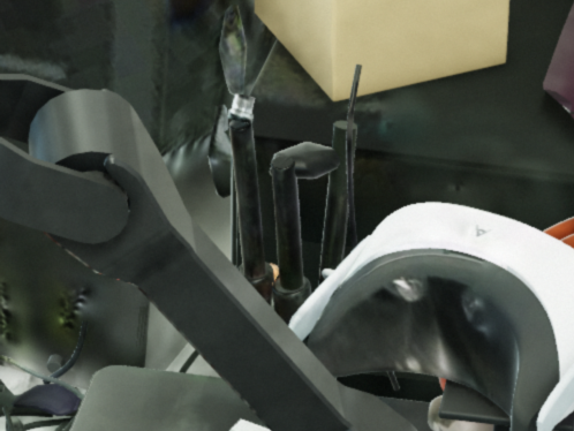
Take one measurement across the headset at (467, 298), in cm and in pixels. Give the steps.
Physical span ≈ 10.8 cm
Edge pixels: (438, 376), (500, 215)
Span in the image = √((500 − 438)² + (376 − 215)²) = 173 px
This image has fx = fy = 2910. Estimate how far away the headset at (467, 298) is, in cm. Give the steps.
Distance = focal length × physical span ÷ span in the image = 2910 × 10.8 ÷ 173 = 181.7 cm
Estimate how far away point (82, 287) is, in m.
3.005
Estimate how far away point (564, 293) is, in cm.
178.0
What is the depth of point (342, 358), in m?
1.819
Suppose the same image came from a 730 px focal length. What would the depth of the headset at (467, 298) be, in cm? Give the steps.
Distance = focal length × physical span ÷ span in the image = 730 × 10.8 ÷ 173 = 45.6 cm
